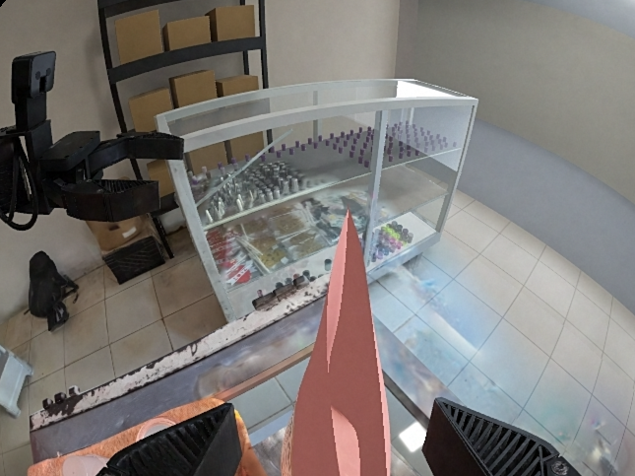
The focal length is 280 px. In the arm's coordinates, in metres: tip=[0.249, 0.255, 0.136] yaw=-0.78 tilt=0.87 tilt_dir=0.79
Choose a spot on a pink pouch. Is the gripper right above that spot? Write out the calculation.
Pink pouch: at (349, 454)
Where the gripper would land: (327, 449)
Offset right in the picture ≈ 0.017 m
Offset up in the picture ≈ -0.004 m
Picture right, in the arm's axes = (cos(yaw), sin(yaw)) = (cos(-0.78), sin(-0.78)) = (0.711, -0.703)
Picture up, in the arm's axes = (-sin(yaw), cos(yaw)) = (0.703, 0.711)
Move = offset right × picture right + offset up × picture up = 0.017 × (0.711, -0.703) + (-0.004) × (0.703, 0.711) = (0.009, -0.015) m
Target = tip + move = (0.249, 0.255) + (0.009, -0.015) = (0.258, 0.240) m
Length of the move = √(0.009² + (-0.015)²) = 0.017 m
Lined up (within 0.02 m)? 0.017 < 0.02, so yes
